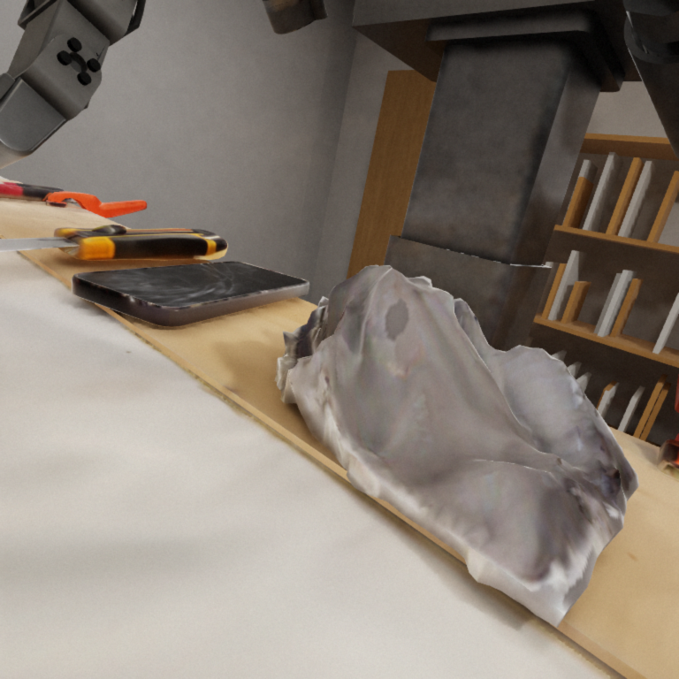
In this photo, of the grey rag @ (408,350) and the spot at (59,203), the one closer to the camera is the grey rag @ (408,350).
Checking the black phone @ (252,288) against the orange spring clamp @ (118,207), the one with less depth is the black phone.
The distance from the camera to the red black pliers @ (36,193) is 57.0 cm.
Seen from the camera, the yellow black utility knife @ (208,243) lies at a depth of 41.0 cm.
